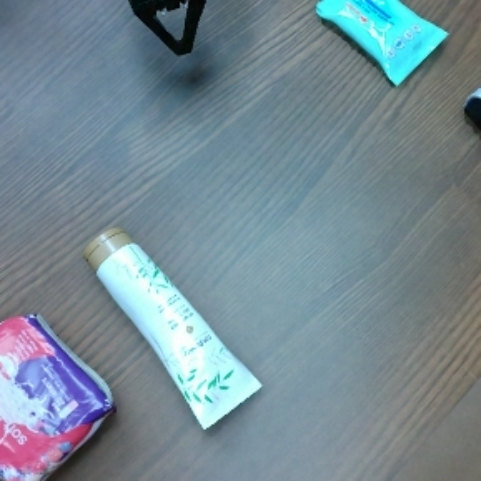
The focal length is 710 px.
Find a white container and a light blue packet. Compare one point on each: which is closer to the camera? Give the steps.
White container: at (188, 332), depth ≈ 66.0 cm
Light blue packet: at (381, 27), depth ≈ 77.1 cm
Comparison: 66.0 < 77.1
Answer: white container
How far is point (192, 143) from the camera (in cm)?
75.3
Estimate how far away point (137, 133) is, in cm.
75.2
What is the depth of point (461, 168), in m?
0.765
